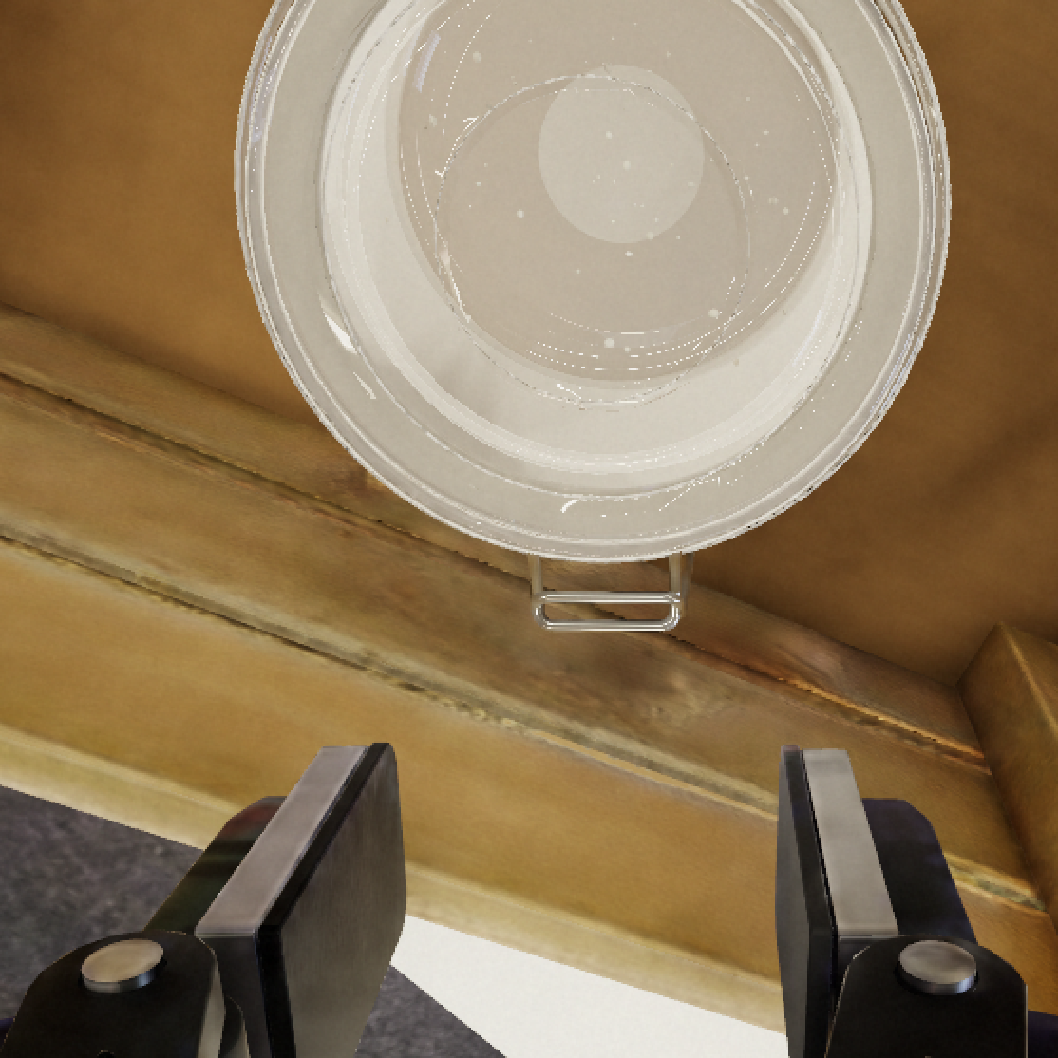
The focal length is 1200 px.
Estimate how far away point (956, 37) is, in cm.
23.9
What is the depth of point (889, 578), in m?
0.29
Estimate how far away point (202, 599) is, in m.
0.20
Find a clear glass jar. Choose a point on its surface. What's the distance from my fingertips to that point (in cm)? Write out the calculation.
Where the fingertips would meet: pixel (589, 825), depth ≈ 12.9 cm
Clear glass jar: pixel (479, 183), depth ≈ 15.4 cm
Ahead = object depth - fingertip depth = 15.4 - 12.9 = 2.5 cm
Right of the fingertips ≈ -1.6 cm
Down from the fingertips ≈ -7.8 cm
Distance = √(ahead² + right² + down²) = √(2.5² + (-1.6)² + (-7.8)²) = 8.3 cm
